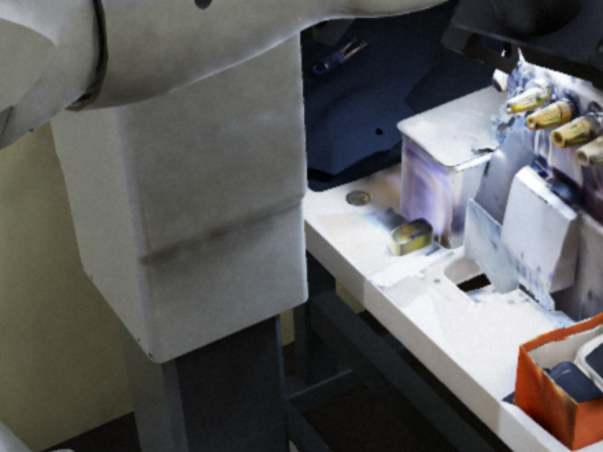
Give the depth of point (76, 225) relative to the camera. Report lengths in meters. Approximately 1.14m
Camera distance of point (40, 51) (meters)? Approximately 0.50m
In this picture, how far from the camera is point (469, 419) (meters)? Approximately 2.01m
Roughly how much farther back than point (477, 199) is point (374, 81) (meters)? Approximately 0.20m
